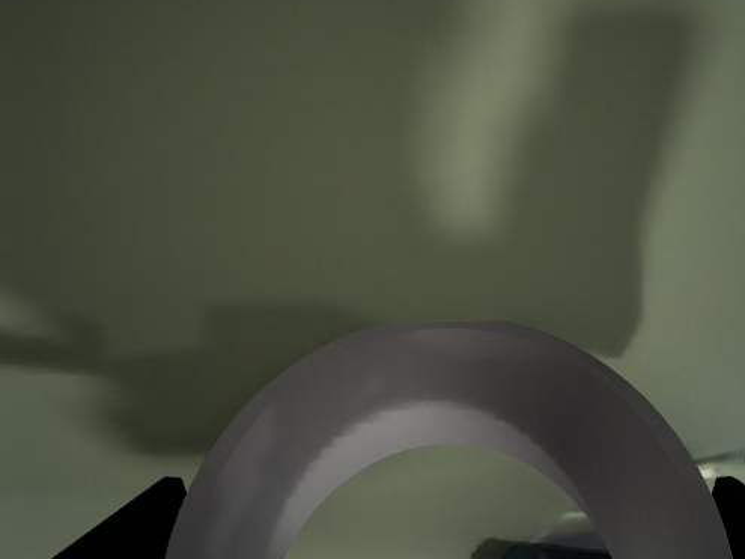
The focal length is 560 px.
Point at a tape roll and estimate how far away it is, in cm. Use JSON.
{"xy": [539, 392], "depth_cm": 12.0}
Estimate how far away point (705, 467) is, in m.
0.17
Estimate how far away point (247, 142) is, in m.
0.08
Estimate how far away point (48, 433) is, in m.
0.13
